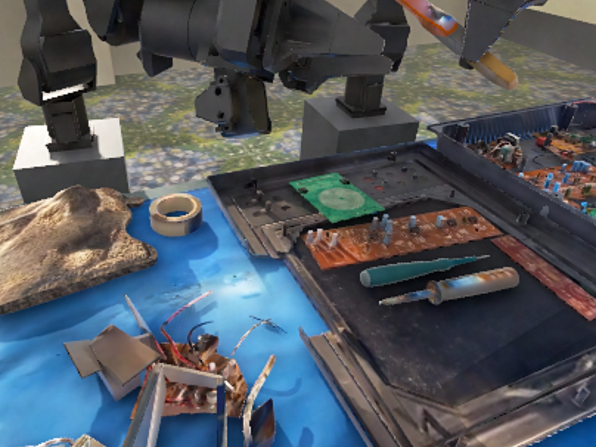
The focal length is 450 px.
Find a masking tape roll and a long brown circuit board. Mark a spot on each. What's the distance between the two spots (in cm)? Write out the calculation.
Masking tape roll: pixel (182, 224), depth ≈ 45.1 cm
Long brown circuit board: pixel (419, 232), depth ≈ 45.1 cm
Offset in the image plane ≈ 24.0 cm
Depth offset = 45.1 − 45.1 = 0.0 cm
Straight-line distance = √(offset in the image plane² + depth offset²) = √(24.0² + 0.0²) = 24.0 cm
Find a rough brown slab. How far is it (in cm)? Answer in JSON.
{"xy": [44, 250], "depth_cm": 40.8}
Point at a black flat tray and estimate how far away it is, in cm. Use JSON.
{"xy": [484, 350], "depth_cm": 33.4}
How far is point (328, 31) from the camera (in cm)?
30.0
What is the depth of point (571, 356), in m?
0.330
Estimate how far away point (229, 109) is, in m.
0.343
